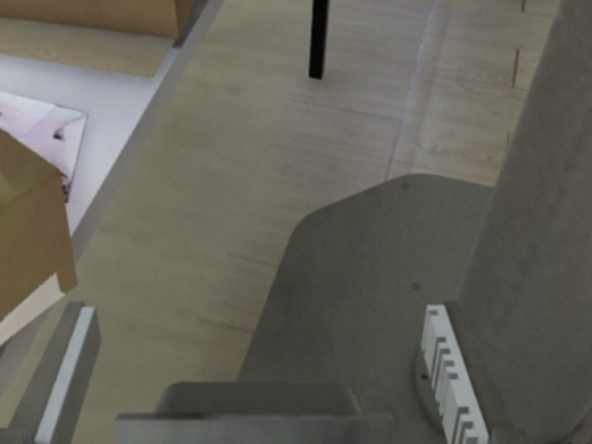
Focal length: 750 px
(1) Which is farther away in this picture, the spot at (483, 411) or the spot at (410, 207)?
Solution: spot at (410, 207)
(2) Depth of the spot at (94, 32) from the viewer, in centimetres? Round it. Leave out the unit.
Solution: 49
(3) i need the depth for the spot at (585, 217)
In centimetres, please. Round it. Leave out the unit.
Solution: 49
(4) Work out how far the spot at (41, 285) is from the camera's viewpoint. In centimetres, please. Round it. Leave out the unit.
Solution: 30
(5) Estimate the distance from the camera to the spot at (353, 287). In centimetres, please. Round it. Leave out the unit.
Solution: 87
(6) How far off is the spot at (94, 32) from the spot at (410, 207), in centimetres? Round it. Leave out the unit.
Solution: 55
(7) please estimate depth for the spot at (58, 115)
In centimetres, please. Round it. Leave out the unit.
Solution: 44
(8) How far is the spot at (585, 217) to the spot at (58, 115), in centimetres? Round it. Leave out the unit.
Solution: 34
